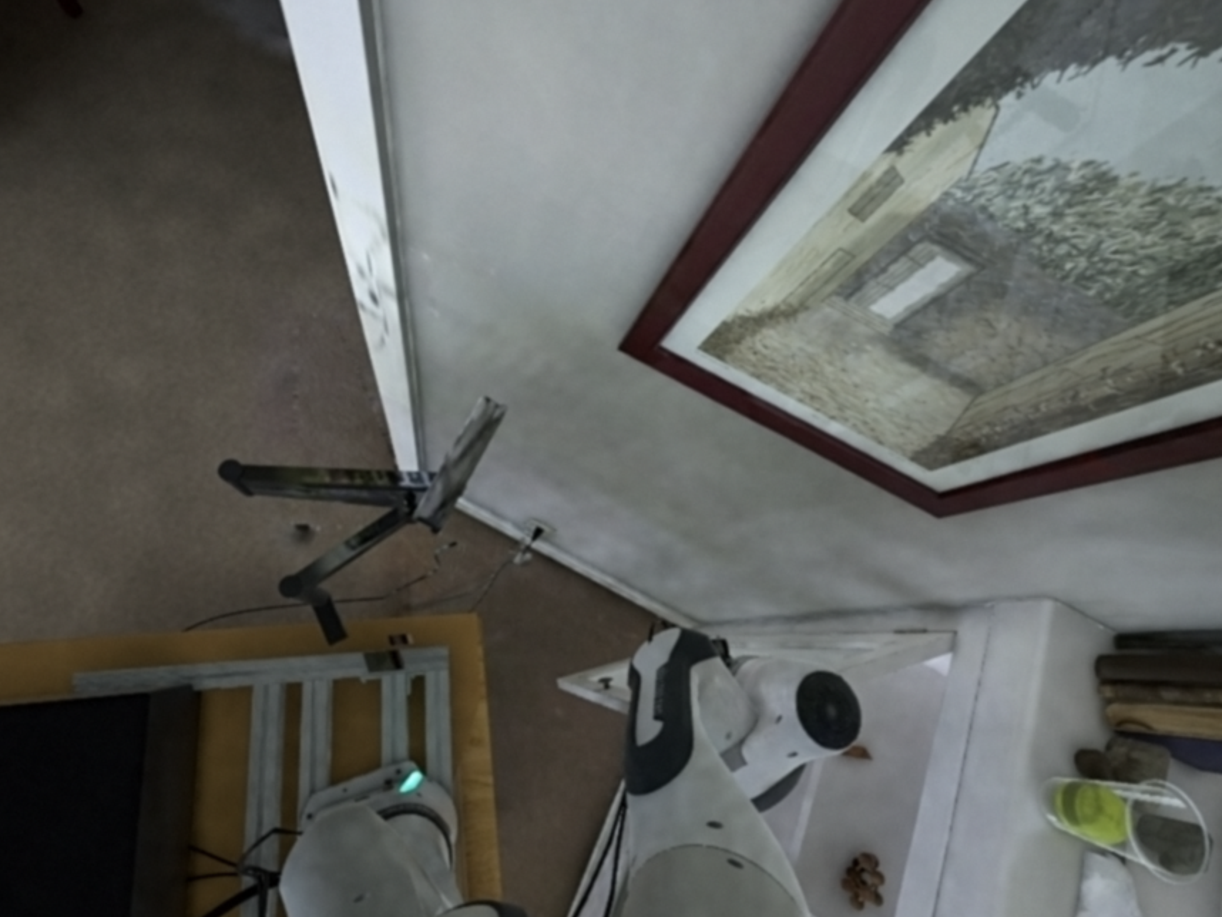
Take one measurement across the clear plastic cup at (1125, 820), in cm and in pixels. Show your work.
Actual span ≈ 9.0 cm
Opposite edges: (1111, 851), (1146, 780)
Span in the image = √((1146 - 1111)² + (851 - 780)²) = 79 px
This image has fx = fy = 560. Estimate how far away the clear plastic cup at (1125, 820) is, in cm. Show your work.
Distance = focal length × actual span / span in the image = 560 × 9.0 / 79 = 63.8 cm
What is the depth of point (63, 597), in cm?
166.0
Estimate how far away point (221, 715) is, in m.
0.860
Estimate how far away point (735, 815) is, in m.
0.363
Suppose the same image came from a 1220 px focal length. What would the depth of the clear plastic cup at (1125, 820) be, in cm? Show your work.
Distance = focal length × actual span / span in the image = 1220 × 9.0 / 79 = 139.0 cm
